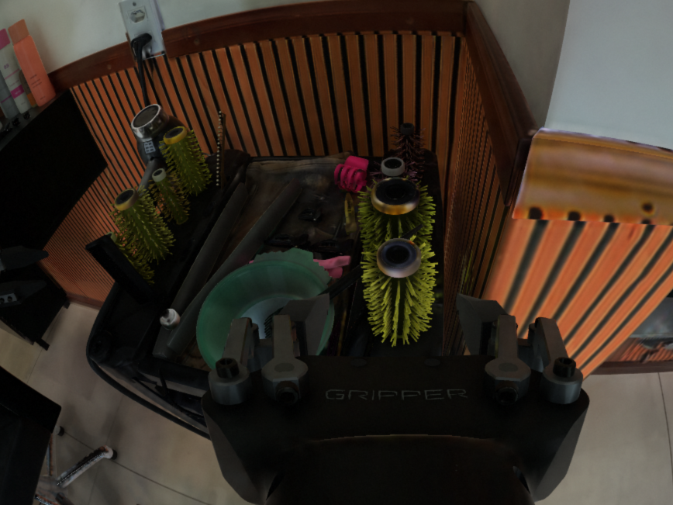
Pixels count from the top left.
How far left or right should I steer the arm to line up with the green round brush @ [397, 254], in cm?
Just about 0.4 centimetres right.
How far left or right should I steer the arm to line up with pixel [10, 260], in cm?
Just about 40.5 centimetres left.
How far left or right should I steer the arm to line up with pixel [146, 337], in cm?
Just about 25.3 centimetres left.
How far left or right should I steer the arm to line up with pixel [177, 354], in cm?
Just about 21.8 centimetres left.
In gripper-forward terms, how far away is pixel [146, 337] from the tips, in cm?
I'd say 11.1 centimetres.
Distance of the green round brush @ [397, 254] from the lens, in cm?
Roughly 25.4 centimetres.
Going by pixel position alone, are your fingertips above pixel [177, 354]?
Yes.
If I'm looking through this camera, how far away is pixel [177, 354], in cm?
The depth is 32.4 centimetres.
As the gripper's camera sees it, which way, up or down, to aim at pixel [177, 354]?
It has to go down to point at pixel [177, 354].
